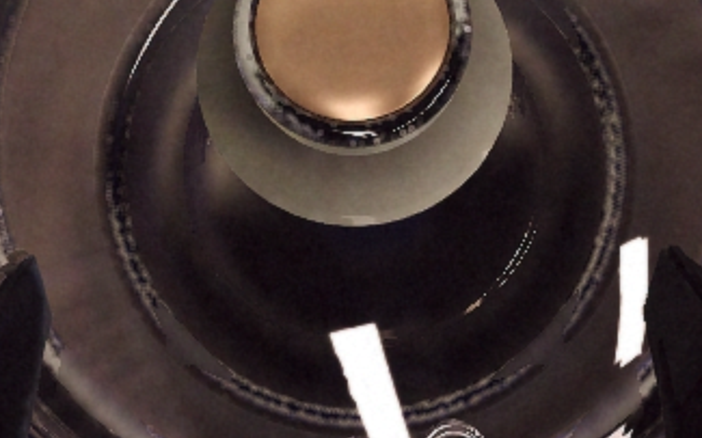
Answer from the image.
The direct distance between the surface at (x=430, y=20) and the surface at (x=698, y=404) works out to 92 millimetres.
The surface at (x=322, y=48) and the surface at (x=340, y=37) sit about 4 millimetres from each other.
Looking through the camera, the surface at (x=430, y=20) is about 150 millimetres away.
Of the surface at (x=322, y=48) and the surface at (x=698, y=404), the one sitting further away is the surface at (x=322, y=48).
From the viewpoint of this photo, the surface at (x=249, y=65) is 151 millimetres away.
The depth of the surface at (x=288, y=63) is 150 millimetres.
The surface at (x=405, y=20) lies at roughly 149 millimetres from the camera.
